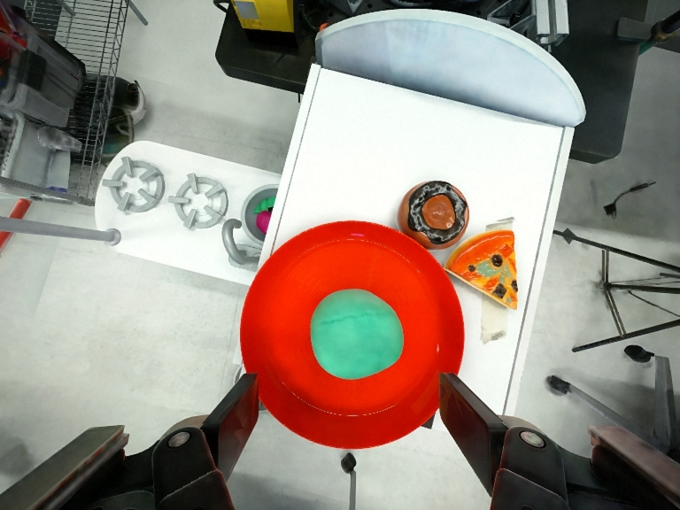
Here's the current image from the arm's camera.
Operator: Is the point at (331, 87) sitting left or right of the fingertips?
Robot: left
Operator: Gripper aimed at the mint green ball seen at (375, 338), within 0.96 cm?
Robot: nope
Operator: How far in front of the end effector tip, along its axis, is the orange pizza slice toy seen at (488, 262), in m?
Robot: 0.071
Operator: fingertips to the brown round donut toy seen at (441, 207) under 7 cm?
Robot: nope
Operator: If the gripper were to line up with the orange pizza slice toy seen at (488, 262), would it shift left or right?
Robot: right
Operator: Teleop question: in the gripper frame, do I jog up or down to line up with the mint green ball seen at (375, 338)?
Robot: up
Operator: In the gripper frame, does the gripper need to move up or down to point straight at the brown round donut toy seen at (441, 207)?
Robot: up
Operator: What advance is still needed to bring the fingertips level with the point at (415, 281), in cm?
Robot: 8.3
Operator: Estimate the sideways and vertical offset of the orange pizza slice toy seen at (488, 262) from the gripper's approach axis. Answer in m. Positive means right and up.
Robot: 0.122, 0.061
